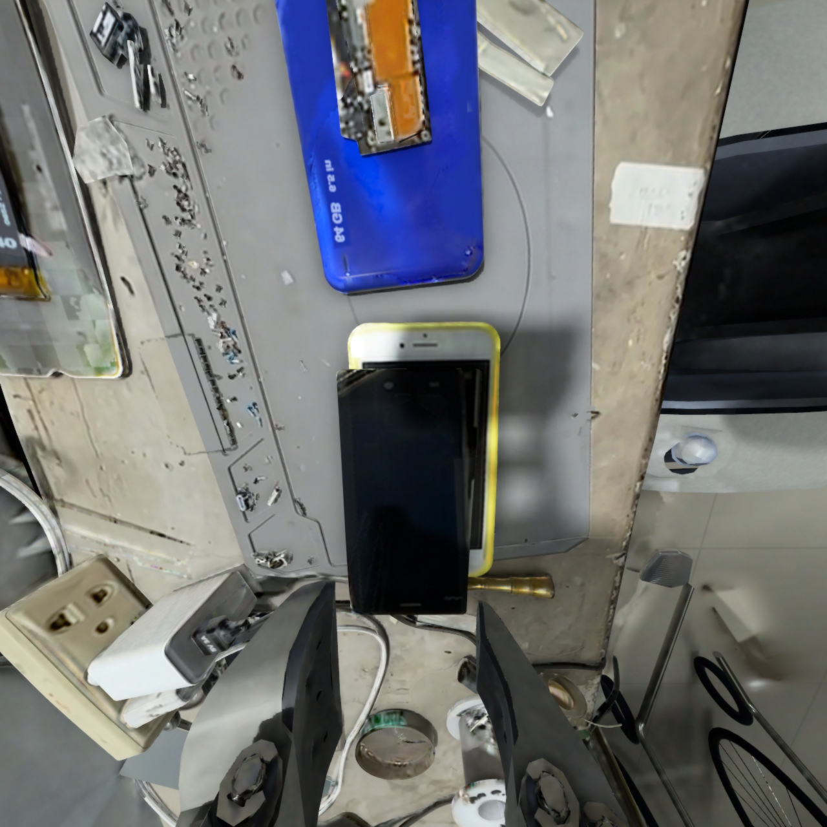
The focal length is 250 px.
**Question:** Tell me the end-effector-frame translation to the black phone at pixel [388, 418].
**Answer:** The hand-frame displacement from the fingertips to the black phone at pixel [388, 418] is 11 mm to the left, 66 mm up and 36 mm forward.

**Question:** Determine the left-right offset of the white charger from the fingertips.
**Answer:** To be in line with the white charger, the fingertips should slide 110 mm to the left.

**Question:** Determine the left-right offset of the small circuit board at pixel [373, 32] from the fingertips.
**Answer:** To be in line with the small circuit board at pixel [373, 32], the fingertips should slide 14 mm to the left.

